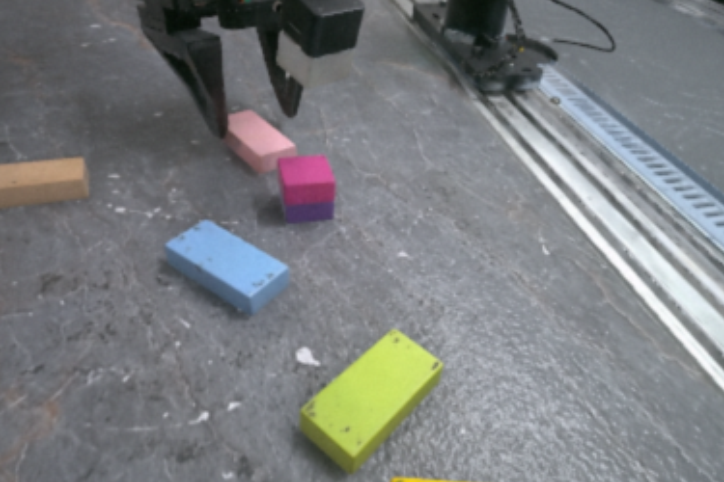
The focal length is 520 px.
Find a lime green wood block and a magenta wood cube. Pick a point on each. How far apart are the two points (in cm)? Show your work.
Lime green wood block: at (367, 411), depth ≈ 21.2 cm
Magenta wood cube: at (311, 178), depth ≈ 30.6 cm
Offset across the image ≈ 11.3 cm
Depth offset = 30.6 - 21.2 = 9.4 cm
Distance = √(offset across the image² + depth offset²) = √(11.3² + 9.4²) = 14.7 cm
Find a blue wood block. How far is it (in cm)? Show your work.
Location: (217, 268)
Edges: (180, 235), (275, 295)
Size in pixels = √((275 - 180)² + (295 - 235)²) = 112 px
Real size ≈ 6.1 cm
Distance from the camera = focal length · real size / size in pixels = 520 · 6.1 / 112 = 28.3 cm
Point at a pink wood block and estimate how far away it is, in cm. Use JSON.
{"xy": [244, 132], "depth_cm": 36.6}
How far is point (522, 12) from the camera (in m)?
0.701
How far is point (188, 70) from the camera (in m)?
0.347
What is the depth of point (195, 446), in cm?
20.8
